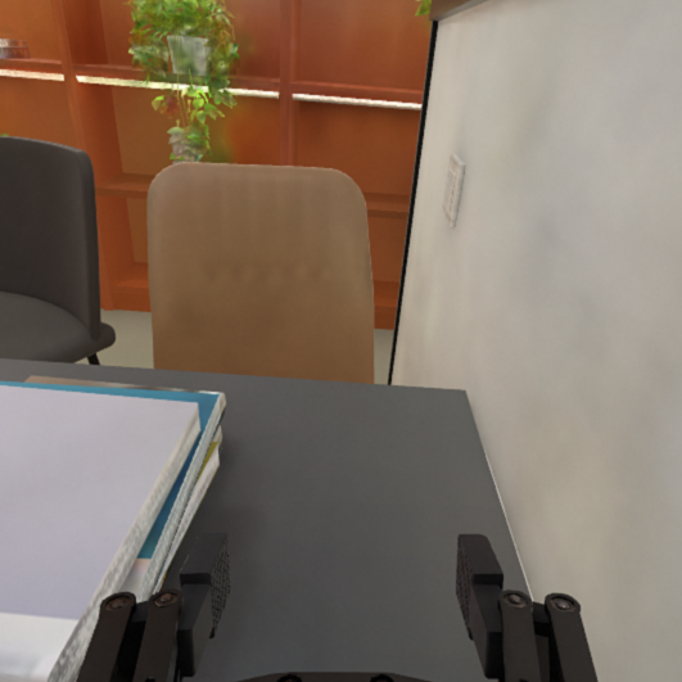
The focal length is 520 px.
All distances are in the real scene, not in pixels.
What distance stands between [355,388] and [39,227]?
3.462 feet

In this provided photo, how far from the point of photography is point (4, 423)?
0.31m

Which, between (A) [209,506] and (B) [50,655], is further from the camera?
(A) [209,506]

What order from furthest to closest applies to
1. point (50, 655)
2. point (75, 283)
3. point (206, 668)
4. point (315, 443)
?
1. point (75, 283)
2. point (315, 443)
3. point (206, 668)
4. point (50, 655)

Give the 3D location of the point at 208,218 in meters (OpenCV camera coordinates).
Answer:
(-0.236, -0.217, 0.944)

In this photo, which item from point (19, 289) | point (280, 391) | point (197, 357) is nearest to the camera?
point (280, 391)

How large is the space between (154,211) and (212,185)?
108 millimetres

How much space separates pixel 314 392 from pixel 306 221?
0.48m

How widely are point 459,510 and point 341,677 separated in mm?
359

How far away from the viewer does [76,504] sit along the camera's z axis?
0.26 meters

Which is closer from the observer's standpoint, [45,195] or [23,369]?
[23,369]

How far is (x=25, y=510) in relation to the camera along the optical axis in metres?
0.25

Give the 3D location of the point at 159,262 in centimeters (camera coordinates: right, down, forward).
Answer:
(-32.1, -13.9, 94.2)

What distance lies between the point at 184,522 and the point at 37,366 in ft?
1.21

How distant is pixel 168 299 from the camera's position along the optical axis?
0.97 metres

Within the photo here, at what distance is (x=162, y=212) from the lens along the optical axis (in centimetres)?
91.8

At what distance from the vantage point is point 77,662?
0.21m

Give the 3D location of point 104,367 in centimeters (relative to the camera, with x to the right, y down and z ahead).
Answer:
(-26.3, 3.0, 59.0)

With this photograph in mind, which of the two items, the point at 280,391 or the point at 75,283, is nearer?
the point at 280,391

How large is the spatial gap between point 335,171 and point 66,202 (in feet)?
2.15

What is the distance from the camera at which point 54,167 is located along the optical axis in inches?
46.83

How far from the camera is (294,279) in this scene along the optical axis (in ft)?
3.27

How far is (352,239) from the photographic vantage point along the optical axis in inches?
37.60
